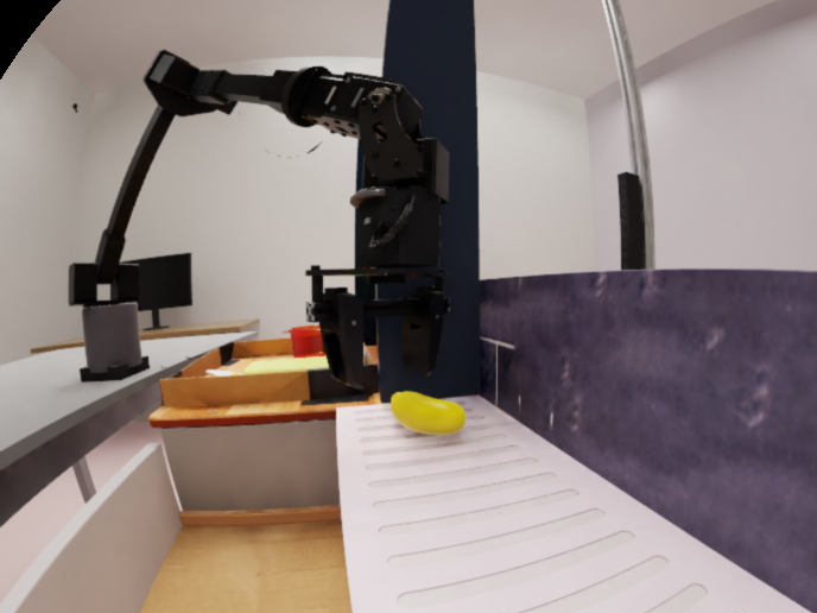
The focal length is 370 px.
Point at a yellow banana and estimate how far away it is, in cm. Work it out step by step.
Pixel: (422, 421)
Edges: (422, 433), (431, 398)
Span in pixels = √((431 − 422)² + (433 − 398)²) = 36 px
Actual span ≈ 2.2 cm
Distance = focal length × actual span ÷ span in pixels = 370 × 2.2 ÷ 36 = 22.6 cm
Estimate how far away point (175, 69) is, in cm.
19.0
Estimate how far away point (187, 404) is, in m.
0.27
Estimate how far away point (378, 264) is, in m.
0.20
